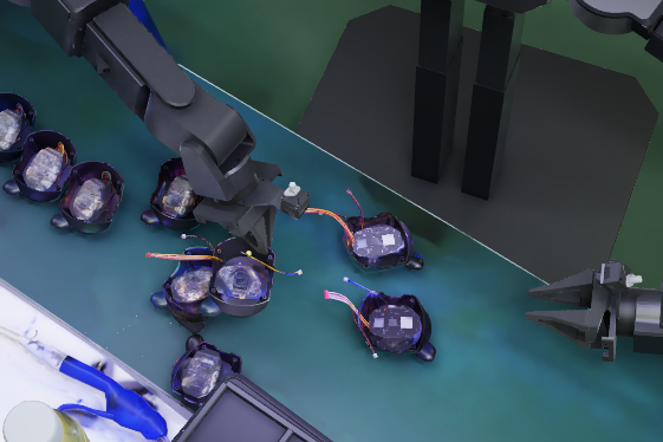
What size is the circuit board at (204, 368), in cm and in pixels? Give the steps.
Actual size ≈ 6.2 cm
Edges: (191, 394), (213, 351)
Apparent size = √((213 − 191)² + (394 − 351)²) = 48 px
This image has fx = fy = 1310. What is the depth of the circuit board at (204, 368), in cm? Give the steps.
Distance = focal length × actual size / apparent size = 1310 × 6.2 / 48 = 169.2 cm
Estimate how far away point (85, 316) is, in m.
1.712
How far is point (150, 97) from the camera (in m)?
1.478
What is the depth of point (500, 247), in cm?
228.5
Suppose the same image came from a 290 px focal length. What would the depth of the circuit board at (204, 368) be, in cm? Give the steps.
Distance = focal length × actual size / apparent size = 290 × 6.2 / 48 = 37.5 cm
